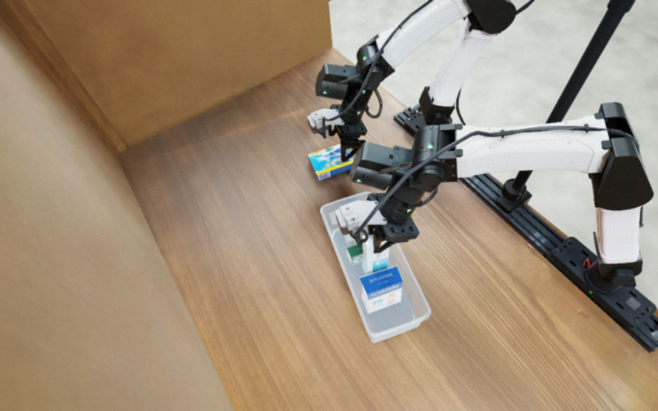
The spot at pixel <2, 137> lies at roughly 18.7 inches from the camera.
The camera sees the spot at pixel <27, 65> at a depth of 31.0 inches.
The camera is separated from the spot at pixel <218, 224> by 39.7 inches.
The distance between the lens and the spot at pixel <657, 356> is 29.7 inches.
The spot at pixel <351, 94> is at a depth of 34.8 inches.
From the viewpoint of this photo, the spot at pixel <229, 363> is 32.2 inches away.
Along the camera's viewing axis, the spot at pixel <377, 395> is 29.9 inches out.
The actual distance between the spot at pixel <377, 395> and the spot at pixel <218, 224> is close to 21.9 inches.
